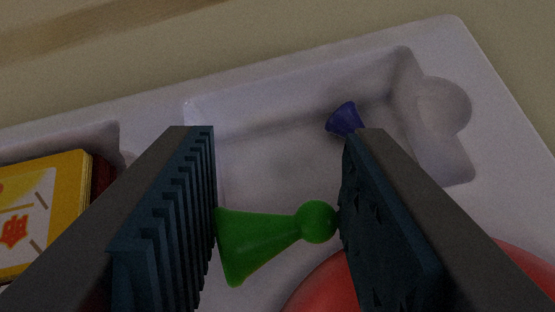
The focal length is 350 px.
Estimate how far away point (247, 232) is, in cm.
7.0
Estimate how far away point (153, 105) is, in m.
0.146
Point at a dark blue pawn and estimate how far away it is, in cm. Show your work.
Location: (344, 119)
Edge pixels: (326, 130), (358, 113)
Apparent span = √((358 − 326)² + (130 − 113)²) = 36 px
Physical span ≈ 1.5 cm
Depth = focal length × physical span ÷ apparent span = 350 × 1.5 ÷ 36 = 14.6 cm
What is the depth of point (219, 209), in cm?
7.3
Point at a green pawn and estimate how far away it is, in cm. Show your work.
Location: (247, 239)
Edge pixels: (218, 249), (337, 222)
Apparent span = √((337 − 218)² + (249 − 222)²) = 122 px
Physical span ≈ 2.5 cm
Depth = focal length × physical span ÷ apparent span = 350 × 2.5 ÷ 122 = 7.2 cm
